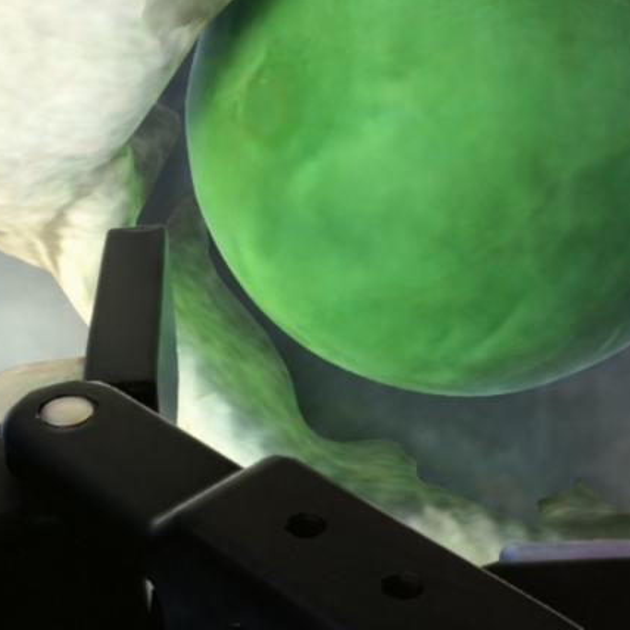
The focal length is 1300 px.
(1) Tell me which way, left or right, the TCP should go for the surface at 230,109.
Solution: Easy: left.
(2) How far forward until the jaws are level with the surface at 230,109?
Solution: The surface at 230,109 is 1.3 cm ahead.
